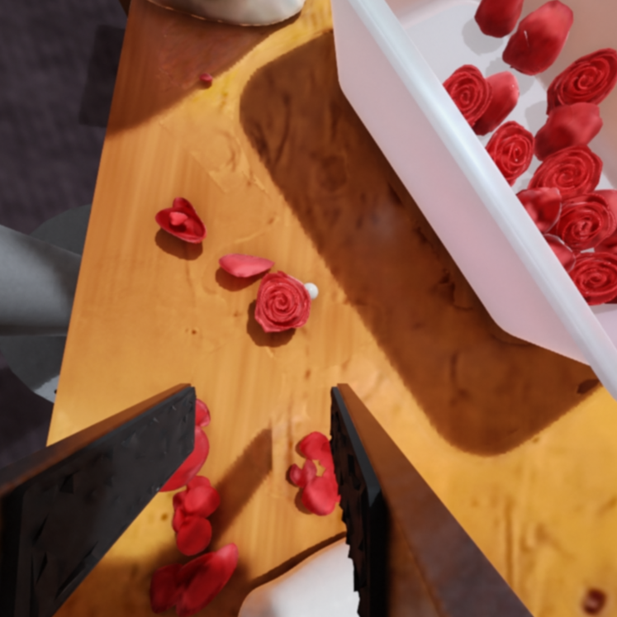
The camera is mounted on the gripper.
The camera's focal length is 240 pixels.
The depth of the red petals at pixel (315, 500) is 13.2 centimeters.
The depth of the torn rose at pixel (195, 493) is 12.7 centimeters.
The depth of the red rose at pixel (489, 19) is 16.9 centimeters.
